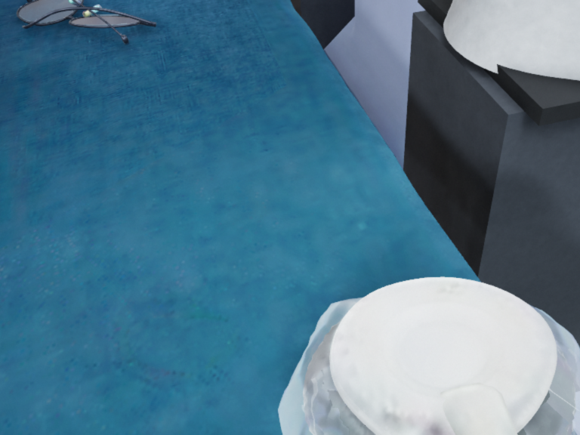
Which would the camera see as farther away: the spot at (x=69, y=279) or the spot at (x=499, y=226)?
The spot at (x=499, y=226)
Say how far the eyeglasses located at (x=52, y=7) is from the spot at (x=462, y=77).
313 mm
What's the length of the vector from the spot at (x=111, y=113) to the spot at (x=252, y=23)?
134 mm
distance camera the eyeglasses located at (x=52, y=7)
487 mm
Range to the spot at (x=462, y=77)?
392 mm
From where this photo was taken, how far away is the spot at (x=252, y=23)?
449 mm
